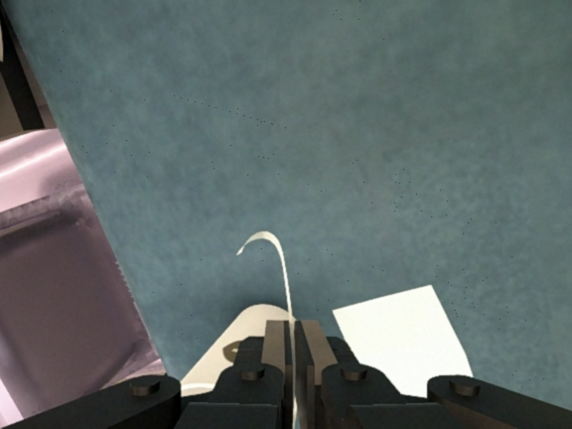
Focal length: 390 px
- What's the camera depth reading for the surface at (210, 147)?
- 9.8 inches
- Given 3 inches, is the thin curved strip at pixel (259, 235) nearer the camera than that?
- no
- How far off is the surface at (295, 353) from the thin curved strip at pixel (259, 235)?
- 1.5 inches
- How far away does the surface at (295, 353) sit from the point where this was shot?
- 4.4 inches
